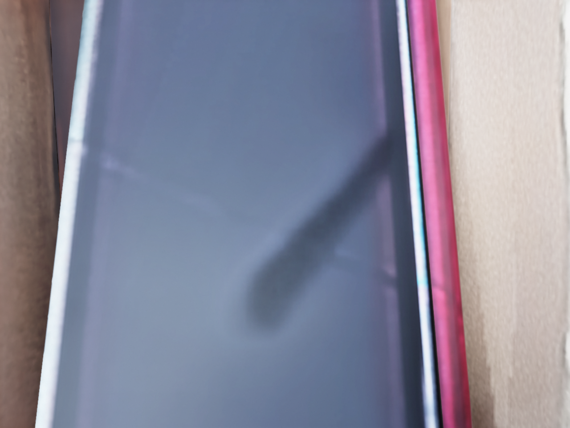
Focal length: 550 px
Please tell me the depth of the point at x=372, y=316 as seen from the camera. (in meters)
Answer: ~0.110 metres
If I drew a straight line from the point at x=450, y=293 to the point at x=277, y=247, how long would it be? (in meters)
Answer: ~0.037 metres
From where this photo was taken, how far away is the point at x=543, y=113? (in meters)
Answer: ~0.099 metres
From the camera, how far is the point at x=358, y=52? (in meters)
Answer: ~0.128 metres
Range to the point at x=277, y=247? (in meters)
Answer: ~0.114 metres
